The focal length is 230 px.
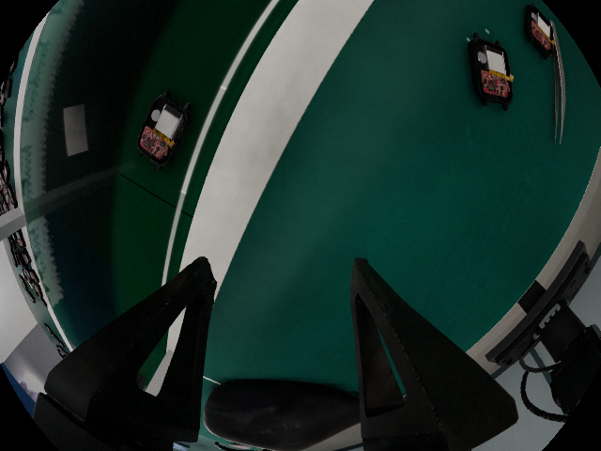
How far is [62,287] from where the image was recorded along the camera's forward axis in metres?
0.250

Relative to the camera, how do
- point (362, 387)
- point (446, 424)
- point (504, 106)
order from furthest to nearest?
point (504, 106), point (362, 387), point (446, 424)

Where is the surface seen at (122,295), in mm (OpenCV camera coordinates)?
(-226, 89, 218)

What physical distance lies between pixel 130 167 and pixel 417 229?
9.21 inches

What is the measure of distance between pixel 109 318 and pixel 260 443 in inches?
11.61

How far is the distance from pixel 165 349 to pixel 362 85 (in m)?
0.378

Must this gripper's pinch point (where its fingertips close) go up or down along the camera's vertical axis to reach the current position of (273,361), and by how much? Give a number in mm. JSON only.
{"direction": "down", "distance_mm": 135}

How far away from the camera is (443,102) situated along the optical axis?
4.42 inches

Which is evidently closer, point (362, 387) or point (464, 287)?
point (362, 387)

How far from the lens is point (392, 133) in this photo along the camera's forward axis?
4.94 inches

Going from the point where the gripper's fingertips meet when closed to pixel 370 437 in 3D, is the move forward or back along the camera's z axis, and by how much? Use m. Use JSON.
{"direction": "back", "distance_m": 0.042}

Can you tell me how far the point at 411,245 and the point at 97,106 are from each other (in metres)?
0.297

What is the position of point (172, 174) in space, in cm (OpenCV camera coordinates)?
(-9.7, -3.9, 15.1)

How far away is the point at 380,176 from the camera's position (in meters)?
0.137

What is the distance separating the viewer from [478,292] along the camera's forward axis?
6.63 inches

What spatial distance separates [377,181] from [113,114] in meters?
0.221

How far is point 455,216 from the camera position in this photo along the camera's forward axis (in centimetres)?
14.2

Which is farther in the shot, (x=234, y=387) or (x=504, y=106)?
(x=234, y=387)

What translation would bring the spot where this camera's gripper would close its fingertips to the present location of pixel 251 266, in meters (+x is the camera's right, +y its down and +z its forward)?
(-0.030, 0.014, 0.080)

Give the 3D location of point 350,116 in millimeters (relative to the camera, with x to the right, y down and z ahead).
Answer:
(30, -66, 124)

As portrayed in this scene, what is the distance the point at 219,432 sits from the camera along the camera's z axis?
229 millimetres

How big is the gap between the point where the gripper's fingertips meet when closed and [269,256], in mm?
76

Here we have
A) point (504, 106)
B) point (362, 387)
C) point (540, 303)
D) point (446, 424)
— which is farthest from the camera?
point (540, 303)

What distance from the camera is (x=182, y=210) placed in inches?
6.39

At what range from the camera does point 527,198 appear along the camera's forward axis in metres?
0.127

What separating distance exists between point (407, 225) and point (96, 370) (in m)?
0.173
